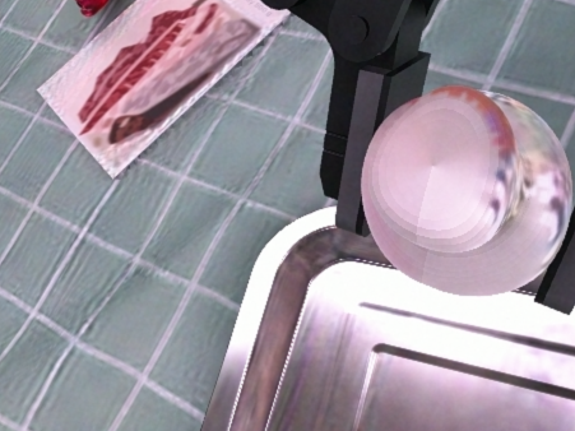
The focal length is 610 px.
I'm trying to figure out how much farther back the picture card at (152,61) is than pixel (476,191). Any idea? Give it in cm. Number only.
25.9
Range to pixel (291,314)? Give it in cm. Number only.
25.5
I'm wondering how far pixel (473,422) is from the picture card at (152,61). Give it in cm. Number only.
24.6
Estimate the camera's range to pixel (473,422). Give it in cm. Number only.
22.5
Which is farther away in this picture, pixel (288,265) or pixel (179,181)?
pixel (179,181)
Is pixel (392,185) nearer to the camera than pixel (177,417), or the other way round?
pixel (392,185)
